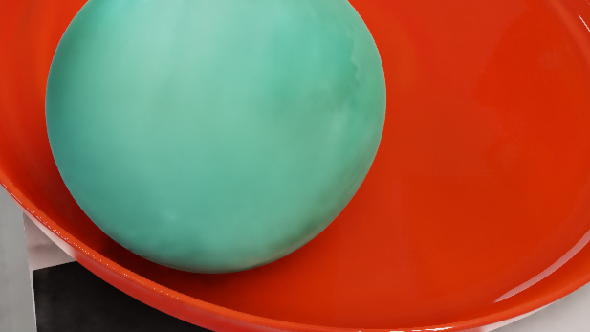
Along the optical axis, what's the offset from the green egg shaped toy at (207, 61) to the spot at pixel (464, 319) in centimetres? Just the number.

3.9

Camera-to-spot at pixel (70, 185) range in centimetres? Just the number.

14.8

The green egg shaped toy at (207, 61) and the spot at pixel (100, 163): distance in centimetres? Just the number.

2.6

